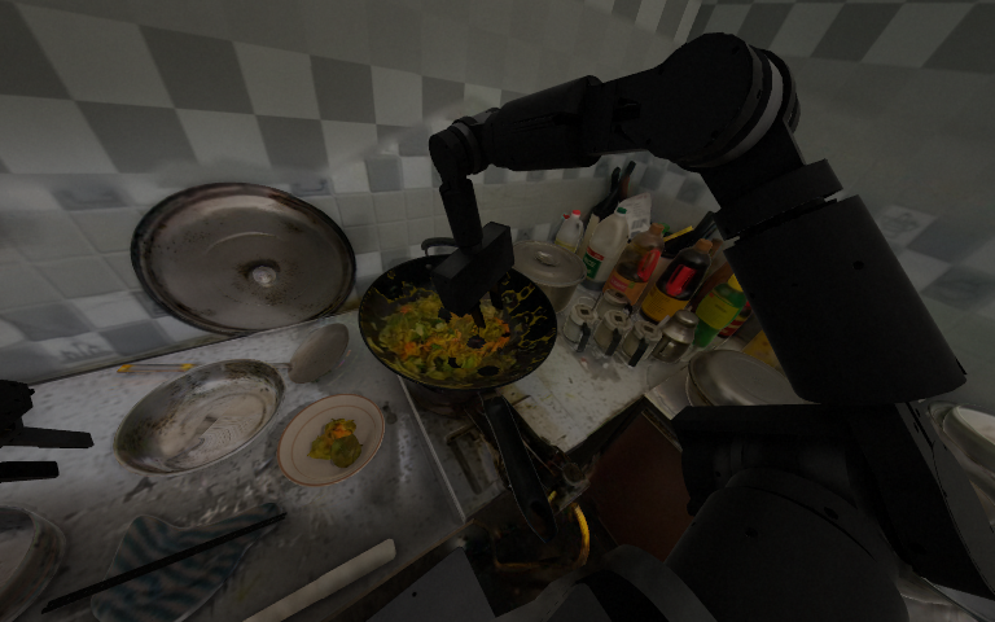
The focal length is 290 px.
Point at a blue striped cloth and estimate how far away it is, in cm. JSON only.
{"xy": [158, 596], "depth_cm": 37.0}
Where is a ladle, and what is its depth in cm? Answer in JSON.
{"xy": [318, 346], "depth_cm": 69.2}
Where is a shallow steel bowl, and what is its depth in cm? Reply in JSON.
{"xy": [224, 398], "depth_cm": 58.2}
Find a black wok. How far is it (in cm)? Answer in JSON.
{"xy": [385, 303], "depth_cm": 57.5}
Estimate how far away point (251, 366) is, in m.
0.59
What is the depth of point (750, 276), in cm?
20.7
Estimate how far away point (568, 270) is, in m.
0.87
